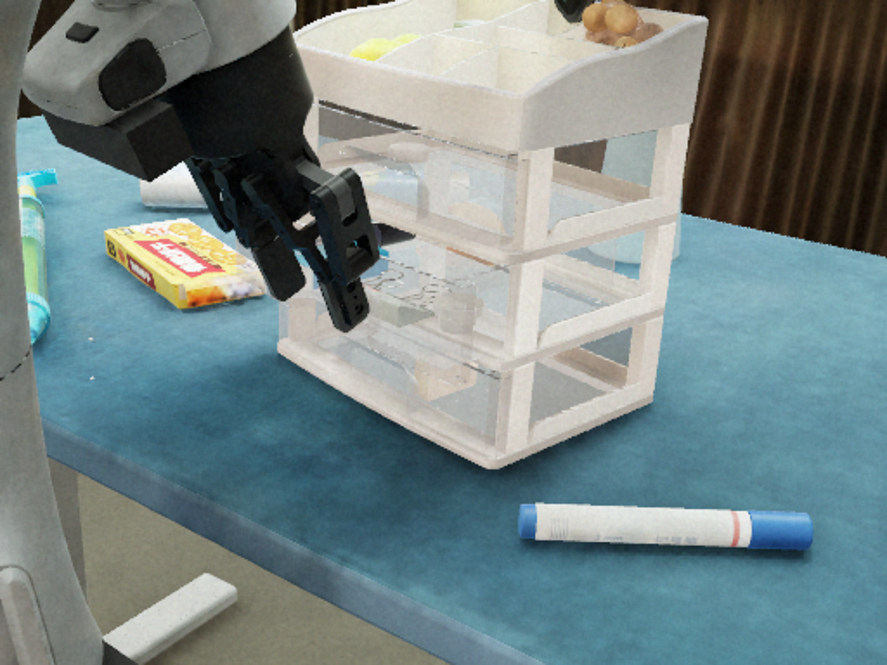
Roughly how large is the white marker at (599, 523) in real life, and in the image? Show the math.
Physical span ≈ 11.7 cm
Opposite edges: (518, 520), (751, 529)
Span in pixels = √((751 − 518)² + (529 − 520)²) = 233 px
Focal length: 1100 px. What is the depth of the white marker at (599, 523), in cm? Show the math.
Depth = focal length × physical span / span in pixels = 1100 × 11.7 / 233 = 55.2 cm
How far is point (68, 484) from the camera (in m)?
1.356
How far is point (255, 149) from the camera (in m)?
0.534
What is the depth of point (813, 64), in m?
1.407
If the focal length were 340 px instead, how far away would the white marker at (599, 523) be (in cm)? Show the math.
Depth = focal length × physical span / span in pixels = 340 × 11.7 / 233 = 17.1 cm
